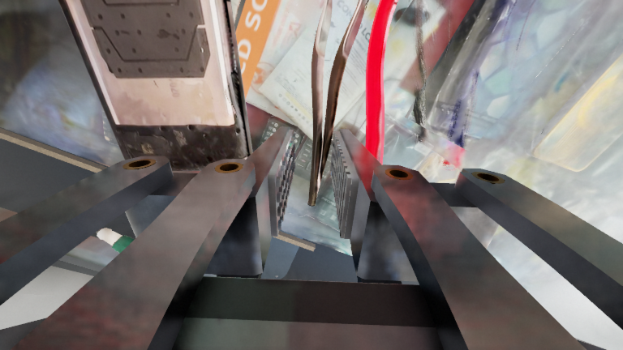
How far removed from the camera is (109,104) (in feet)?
0.341

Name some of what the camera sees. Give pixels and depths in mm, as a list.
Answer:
- red brush [382,28]: 88 mm
- curved metal tweezers [318,65]: 96 mm

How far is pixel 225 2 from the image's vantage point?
3.42 inches

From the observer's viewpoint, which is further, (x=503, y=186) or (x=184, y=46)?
(x=184, y=46)

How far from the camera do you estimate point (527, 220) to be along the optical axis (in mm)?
33

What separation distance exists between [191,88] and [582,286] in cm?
13.0

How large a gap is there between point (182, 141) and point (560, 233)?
0.444ft

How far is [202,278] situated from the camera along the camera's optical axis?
0.027 meters

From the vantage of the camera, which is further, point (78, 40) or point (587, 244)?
point (78, 40)

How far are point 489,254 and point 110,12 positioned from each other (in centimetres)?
14.7

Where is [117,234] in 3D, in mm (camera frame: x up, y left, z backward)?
(-41, 134, -144)

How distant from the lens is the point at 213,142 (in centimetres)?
11.1

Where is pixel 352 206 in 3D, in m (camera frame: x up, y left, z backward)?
(-0.009, -0.012, -0.060)

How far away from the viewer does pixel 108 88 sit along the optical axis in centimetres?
10.1

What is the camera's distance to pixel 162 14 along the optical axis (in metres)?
0.088

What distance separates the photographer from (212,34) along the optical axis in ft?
0.298
